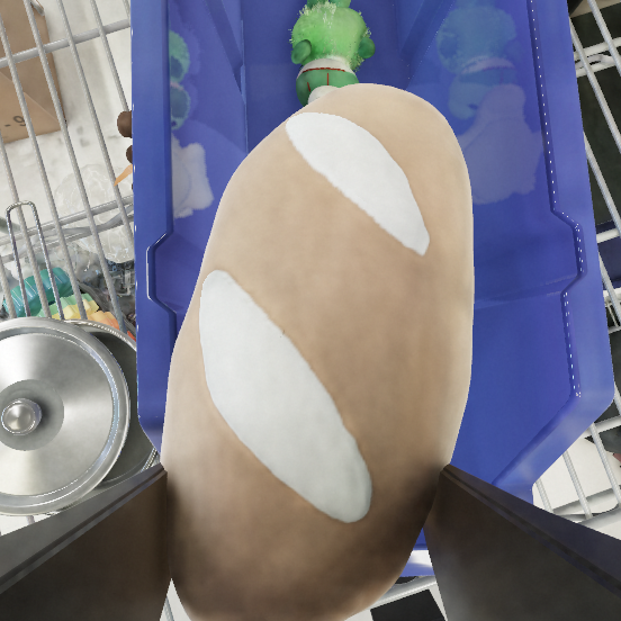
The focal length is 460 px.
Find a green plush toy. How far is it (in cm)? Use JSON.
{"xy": [336, 54], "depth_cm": 25.1}
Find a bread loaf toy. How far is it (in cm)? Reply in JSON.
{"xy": [314, 325], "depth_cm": 7.6}
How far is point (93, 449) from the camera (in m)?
0.236
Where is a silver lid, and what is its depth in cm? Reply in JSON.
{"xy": [47, 384], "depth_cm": 23.4}
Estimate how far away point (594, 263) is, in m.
0.135
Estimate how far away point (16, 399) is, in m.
0.225
